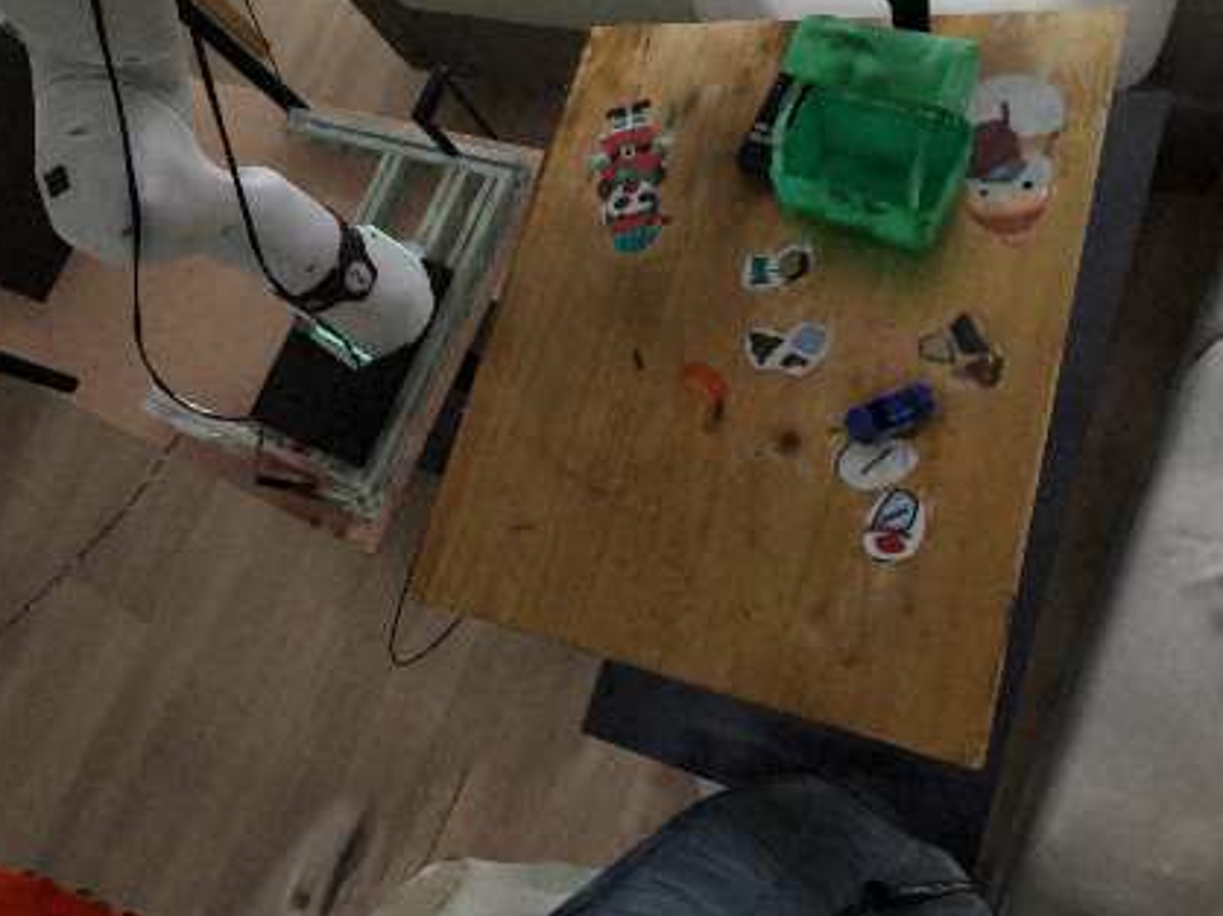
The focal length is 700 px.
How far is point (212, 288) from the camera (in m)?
1.115
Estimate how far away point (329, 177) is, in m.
1.091
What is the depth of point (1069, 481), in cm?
97.6
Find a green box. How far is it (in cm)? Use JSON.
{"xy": [879, 188], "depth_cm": 58.2}
